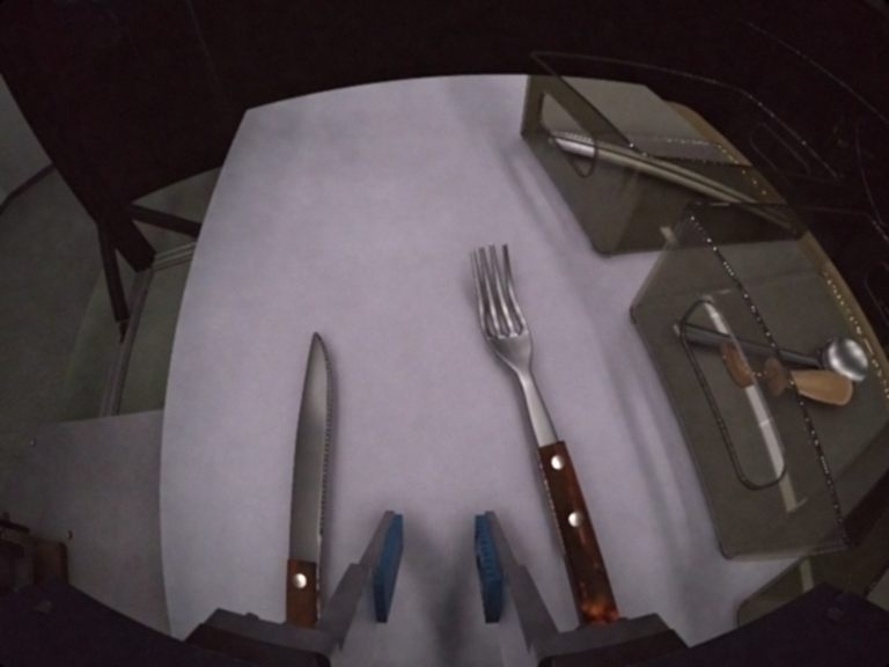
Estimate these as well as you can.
Input: Before approaching the wooden handled knife located at (x=308, y=504), how far must I move horizontally and vertically to be lined up?
Output: 5.5 cm left and 0.5 cm up.
Input: Which is closer to the gripper's fingertips, the smoky clear bin located at (x=649, y=187) or the tan utensil located at (x=838, y=391)?
Output: The smoky clear bin.
Input: What is the distance between the camera and the wooden handled knife located at (x=308, y=504)?
Output: Approximately 14.2 cm.
